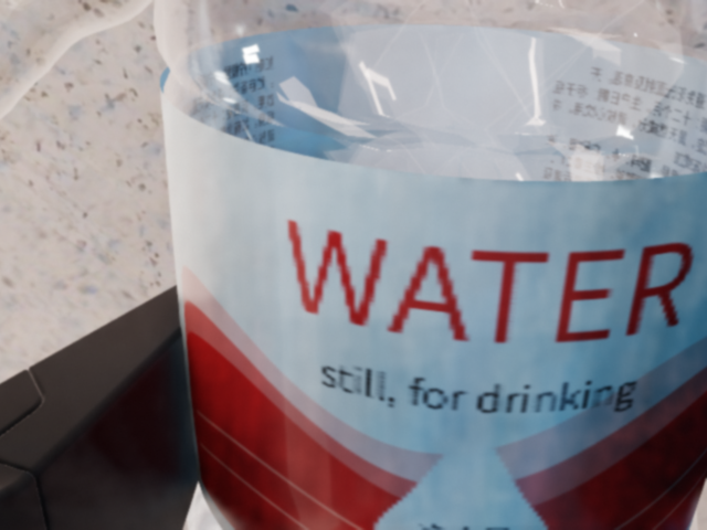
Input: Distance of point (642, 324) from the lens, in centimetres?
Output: 6cm.
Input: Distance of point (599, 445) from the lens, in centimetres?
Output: 7cm.
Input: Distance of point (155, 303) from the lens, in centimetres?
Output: 9cm.
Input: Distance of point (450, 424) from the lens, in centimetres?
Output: 6cm.
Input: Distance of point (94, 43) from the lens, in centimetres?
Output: 20cm.
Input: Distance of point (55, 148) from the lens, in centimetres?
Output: 21cm.
